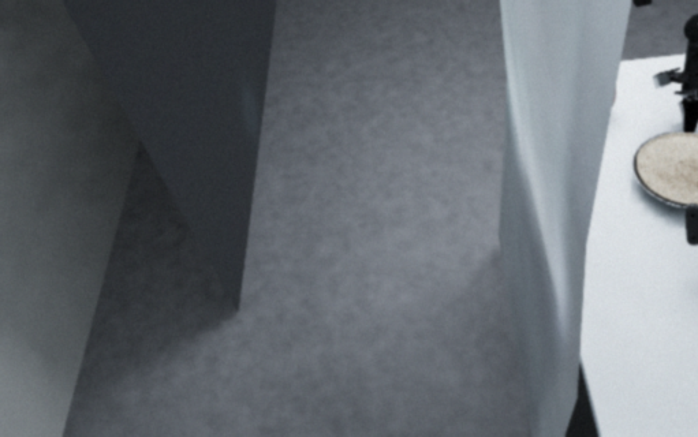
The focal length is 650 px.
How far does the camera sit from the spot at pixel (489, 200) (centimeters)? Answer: Maybe 246 centimetres.
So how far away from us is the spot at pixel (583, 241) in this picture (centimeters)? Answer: About 84 centimetres.
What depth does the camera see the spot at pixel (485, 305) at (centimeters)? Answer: Roughly 219 centimetres from the viewpoint.
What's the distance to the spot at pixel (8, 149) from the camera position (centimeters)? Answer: Roughly 200 centimetres.
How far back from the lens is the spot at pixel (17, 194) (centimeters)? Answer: 202 centimetres.
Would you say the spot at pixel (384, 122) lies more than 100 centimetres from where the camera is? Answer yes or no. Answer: Yes
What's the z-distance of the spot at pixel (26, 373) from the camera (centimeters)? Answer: 198 centimetres, roughly.
